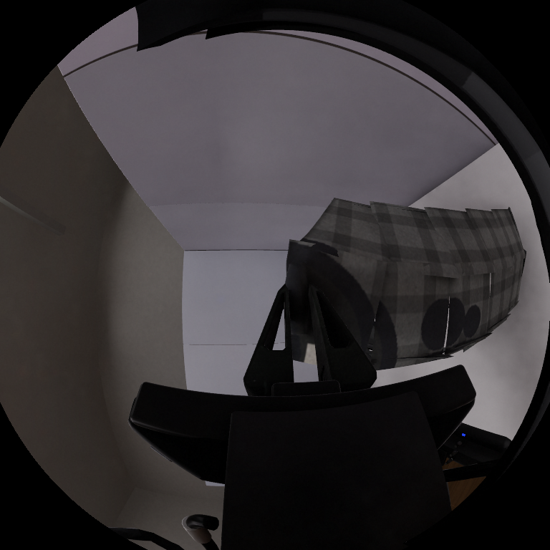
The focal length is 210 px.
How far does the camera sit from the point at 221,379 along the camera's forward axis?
0.782 meters

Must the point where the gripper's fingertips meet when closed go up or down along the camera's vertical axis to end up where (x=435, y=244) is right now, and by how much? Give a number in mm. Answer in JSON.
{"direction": "up", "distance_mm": 41}

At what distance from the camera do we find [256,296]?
0.869 metres

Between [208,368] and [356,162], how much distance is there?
0.868 m

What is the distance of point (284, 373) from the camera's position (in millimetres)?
66

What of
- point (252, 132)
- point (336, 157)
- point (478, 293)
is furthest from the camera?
point (336, 157)

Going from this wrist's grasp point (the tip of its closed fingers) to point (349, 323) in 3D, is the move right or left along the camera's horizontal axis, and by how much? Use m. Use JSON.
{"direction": "right", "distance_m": 0.038}

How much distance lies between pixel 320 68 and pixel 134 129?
283mm

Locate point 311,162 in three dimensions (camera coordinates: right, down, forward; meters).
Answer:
(0.069, -0.214, 0.356)

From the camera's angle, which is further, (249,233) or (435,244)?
(249,233)

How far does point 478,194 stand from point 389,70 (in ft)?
1.045

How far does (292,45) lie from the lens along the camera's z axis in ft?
0.424

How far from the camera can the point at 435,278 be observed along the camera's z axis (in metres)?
0.136

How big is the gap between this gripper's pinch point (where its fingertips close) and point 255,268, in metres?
0.772

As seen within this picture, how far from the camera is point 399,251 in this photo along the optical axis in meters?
0.149

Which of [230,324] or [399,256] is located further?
[230,324]

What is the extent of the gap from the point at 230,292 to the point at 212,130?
2.199 feet

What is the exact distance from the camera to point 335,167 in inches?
14.50

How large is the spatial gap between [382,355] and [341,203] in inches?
5.56

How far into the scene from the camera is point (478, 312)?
13.6 centimetres

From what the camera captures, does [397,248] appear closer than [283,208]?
Yes

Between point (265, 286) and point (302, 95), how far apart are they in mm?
740

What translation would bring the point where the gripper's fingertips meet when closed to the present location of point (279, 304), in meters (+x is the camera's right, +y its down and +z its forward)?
(-0.012, 0.001, -0.021)

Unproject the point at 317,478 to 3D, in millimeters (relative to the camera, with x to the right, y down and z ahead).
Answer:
(7, 35, 23)

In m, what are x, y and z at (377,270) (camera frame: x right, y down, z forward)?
(0.073, -0.003, 0.137)

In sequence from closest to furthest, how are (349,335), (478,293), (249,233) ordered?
1. (349,335)
2. (478,293)
3. (249,233)

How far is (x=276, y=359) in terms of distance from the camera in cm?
7.2
